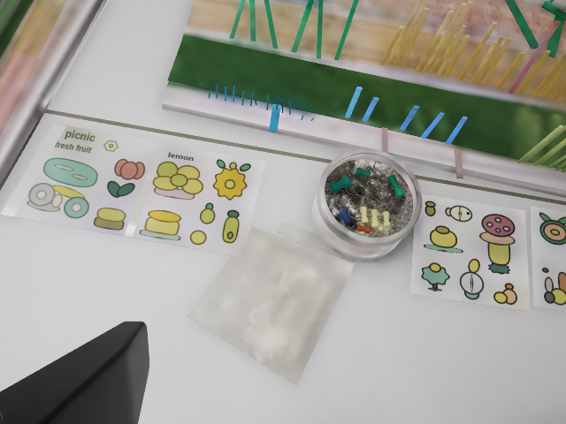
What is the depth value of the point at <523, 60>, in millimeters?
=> I'd estimate 424 mm.
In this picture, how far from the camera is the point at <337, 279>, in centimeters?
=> The camera is 35.0 cm from the point at <337, 279>.
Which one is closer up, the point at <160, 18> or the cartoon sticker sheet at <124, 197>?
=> The cartoon sticker sheet at <124, 197>, by the look of it.
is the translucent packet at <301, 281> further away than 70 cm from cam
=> No
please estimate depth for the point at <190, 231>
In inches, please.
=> Somewhere near 14.0 in.
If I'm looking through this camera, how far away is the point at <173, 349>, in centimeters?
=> Around 32.9 cm.
